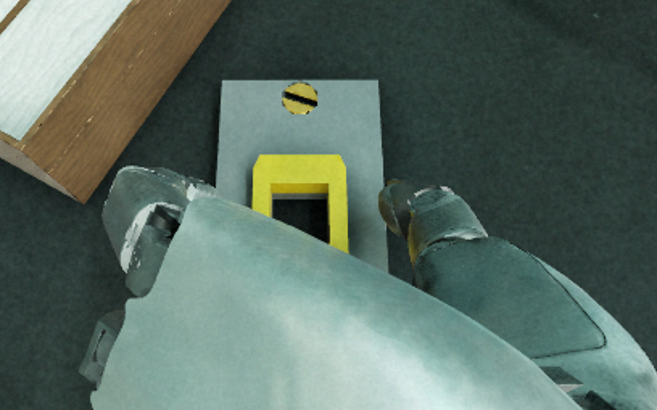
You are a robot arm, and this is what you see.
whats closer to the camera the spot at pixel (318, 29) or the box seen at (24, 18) the box seen at (24, 18)
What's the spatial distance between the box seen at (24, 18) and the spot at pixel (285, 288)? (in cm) 22.6 cm
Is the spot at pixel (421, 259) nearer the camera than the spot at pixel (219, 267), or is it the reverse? the spot at pixel (219, 267)
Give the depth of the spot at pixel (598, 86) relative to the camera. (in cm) 29.3 cm
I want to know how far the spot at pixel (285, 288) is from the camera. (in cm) 8.3 cm
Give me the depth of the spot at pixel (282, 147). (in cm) 25.5 cm
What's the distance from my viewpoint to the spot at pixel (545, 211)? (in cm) 27.1 cm
